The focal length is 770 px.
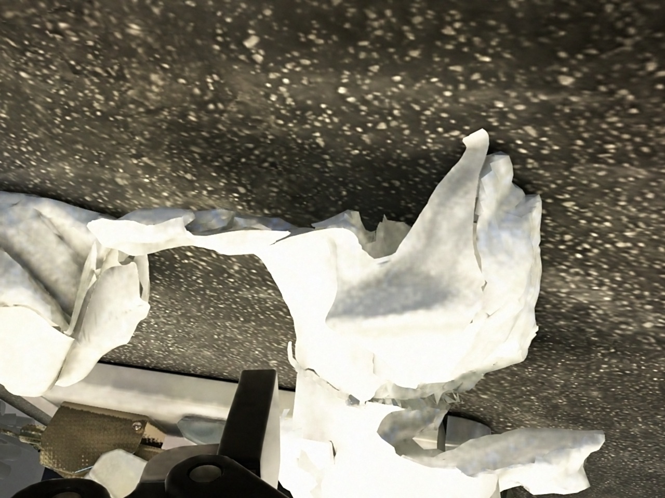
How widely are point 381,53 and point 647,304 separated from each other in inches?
5.91

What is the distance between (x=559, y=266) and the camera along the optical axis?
27.2 centimetres

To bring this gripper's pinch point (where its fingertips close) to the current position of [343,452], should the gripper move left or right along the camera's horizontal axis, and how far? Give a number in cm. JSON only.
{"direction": "left", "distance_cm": 2.8}

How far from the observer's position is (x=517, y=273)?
0.206 metres

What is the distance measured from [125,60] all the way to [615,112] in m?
0.137

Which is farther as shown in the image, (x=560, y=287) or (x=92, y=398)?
(x=92, y=398)

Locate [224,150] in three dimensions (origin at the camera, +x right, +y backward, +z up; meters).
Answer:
(-0.036, -0.254, 0.033)

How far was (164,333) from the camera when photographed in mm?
426

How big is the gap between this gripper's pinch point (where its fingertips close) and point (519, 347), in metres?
0.107

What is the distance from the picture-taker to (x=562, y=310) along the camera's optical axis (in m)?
0.301

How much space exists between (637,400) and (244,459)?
0.293m

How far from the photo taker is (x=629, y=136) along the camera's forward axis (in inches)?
8.09

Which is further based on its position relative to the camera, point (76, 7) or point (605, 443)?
point (605, 443)

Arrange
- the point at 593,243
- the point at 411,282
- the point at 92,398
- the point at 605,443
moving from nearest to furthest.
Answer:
the point at 411,282, the point at 593,243, the point at 605,443, the point at 92,398

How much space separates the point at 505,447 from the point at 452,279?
9.6 centimetres

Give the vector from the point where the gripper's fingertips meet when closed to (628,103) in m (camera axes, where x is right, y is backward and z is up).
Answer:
(0.043, -0.025, 0.067)

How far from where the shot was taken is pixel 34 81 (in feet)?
0.798

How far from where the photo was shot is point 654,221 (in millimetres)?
237

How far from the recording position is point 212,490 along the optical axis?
105mm

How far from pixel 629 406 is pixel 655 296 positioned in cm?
11.7

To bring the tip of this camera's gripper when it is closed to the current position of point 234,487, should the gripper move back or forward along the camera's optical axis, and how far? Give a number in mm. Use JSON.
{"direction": "back", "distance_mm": 64}

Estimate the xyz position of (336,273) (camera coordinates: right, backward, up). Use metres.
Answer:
(0.001, -0.224, -0.007)

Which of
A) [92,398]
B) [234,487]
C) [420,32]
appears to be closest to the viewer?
[234,487]

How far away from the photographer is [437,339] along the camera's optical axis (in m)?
0.207

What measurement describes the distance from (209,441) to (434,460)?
0.241m

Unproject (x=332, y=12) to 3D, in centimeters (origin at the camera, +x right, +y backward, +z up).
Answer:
(0.0, -19.0, 5.8)
